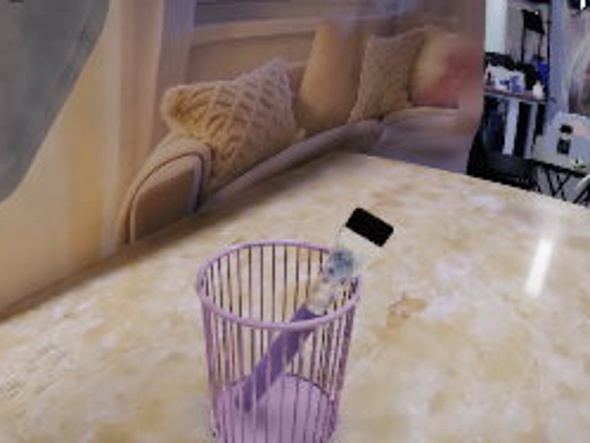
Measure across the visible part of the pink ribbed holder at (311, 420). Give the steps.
True size ≈ 6.7 cm
Edge pixels: (206, 354), (347, 354)
Apparent size = 347 - 206 = 141 px
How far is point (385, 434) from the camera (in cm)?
23.2
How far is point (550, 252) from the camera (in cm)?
41.9
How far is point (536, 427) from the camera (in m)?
0.217
